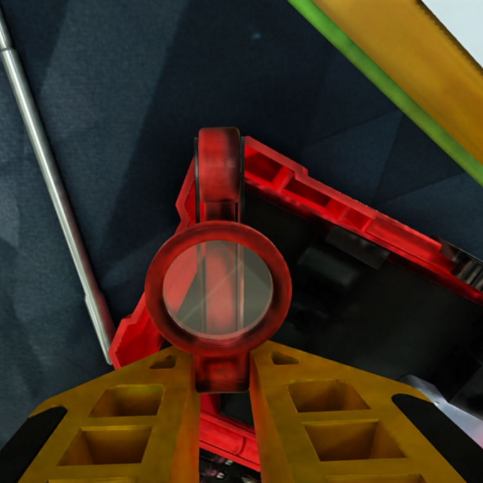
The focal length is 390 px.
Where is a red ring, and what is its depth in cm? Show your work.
Position in the image: (222, 260)
Opposite edges: (165, 242), (291, 286)
Size in the image = √((291 − 165)² + (286 − 242)²) = 133 px
Real size ≈ 2.5 cm
Distance = focal length × real size / size in the image = 390 × 2.5 / 133 = 7.3 cm
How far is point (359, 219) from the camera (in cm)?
11.1
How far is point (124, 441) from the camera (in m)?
0.060
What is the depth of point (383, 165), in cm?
12.2
